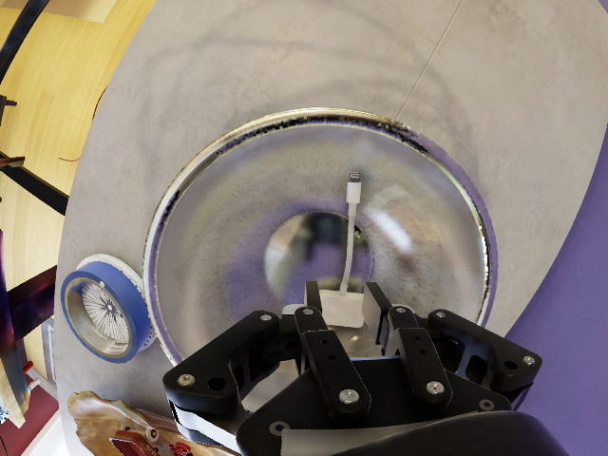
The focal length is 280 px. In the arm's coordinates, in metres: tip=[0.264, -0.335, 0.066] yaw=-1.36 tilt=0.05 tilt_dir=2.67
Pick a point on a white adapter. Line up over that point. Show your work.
White adapter: pixel (347, 313)
Where the gripper would land: (333, 270)
Gap right in the picture ≈ 0.011 m
Gap up in the picture ≈ -0.028 m
Picture right, in the arm's axes = (cos(yaw), sin(yaw)) = (cos(-1.36), sin(-1.36)) = (0.209, -0.978)
Picture up, in the arm's axes = (-sin(yaw), cos(yaw)) = (0.978, 0.209)
Move = gap right · picture right + gap up · picture up = 0.011 · (0.209, -0.978) + (-0.028) · (0.978, 0.209) = (-0.025, -0.017) m
Goal = tip + move = (0.264, -0.335) + (-0.025, -0.017) = (0.239, -0.352) m
Distance to move = √((-0.025)² + (-0.017)²) = 0.030 m
Lined up before the move (within 0.02 m)? 0.030 ≥ 0.02, so no
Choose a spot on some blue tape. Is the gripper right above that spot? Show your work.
Blue tape: pixel (123, 299)
Where the gripper would land: (333, 270)
Gap right in the picture ≈ -0.163 m
Gap up in the picture ≈ -0.026 m
Picture right, in the arm's axes = (cos(yaw), sin(yaw)) = (cos(-1.36), sin(-1.36)) = (0.209, -0.978)
Picture up, in the arm's axes = (-sin(yaw), cos(yaw)) = (0.978, 0.209)
Move = gap right · picture right + gap up · picture up = -0.163 · (0.209, -0.978) + (-0.026) · (0.978, 0.209) = (-0.059, 0.154) m
Goal = tip + move = (0.264, -0.335) + (-0.059, 0.154) = (0.205, -0.181) m
Distance to move = √((-0.059)² + 0.154²) = 0.165 m
Lined up (within 0.02 m)? 0.165 ≥ 0.02, so no
